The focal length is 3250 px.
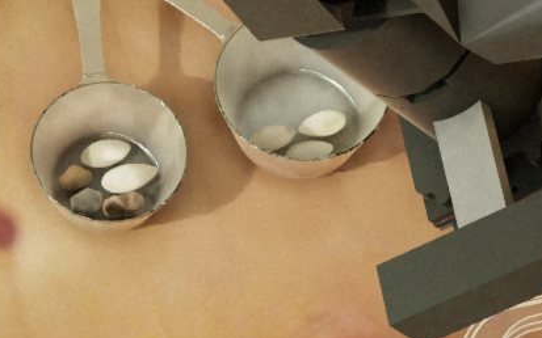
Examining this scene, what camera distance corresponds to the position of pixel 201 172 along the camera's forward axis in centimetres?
130.3

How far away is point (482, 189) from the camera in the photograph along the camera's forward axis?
46.15 inches

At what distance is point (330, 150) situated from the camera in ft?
4.282

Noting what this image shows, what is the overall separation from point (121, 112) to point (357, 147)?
0.315ft

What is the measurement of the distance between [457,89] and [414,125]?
64mm

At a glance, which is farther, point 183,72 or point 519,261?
point 183,72

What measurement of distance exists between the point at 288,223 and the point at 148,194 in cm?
5.7

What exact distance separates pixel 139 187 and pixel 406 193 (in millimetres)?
107

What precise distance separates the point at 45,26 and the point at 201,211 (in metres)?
0.105

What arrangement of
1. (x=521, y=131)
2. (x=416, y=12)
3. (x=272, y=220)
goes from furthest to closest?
1. (x=272, y=220)
2. (x=521, y=131)
3. (x=416, y=12)

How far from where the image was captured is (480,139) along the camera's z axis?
1180mm

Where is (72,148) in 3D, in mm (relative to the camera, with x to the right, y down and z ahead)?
(-79, -8, 1300)

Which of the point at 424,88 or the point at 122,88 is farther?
the point at 122,88

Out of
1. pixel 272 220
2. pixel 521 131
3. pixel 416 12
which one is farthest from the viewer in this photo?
pixel 272 220

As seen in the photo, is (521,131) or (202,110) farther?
(202,110)

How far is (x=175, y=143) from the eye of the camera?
4.210 feet

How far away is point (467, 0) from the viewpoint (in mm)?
1115

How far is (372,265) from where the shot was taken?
1.290m

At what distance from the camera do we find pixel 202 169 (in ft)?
4.277

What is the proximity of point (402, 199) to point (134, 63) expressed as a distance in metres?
0.123

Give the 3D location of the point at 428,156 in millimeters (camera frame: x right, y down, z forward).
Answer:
(60, -5, 1229)

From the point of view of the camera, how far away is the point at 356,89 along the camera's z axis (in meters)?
1.316

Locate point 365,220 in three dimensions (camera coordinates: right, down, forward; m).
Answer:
(0.038, 0.021, 1.299)
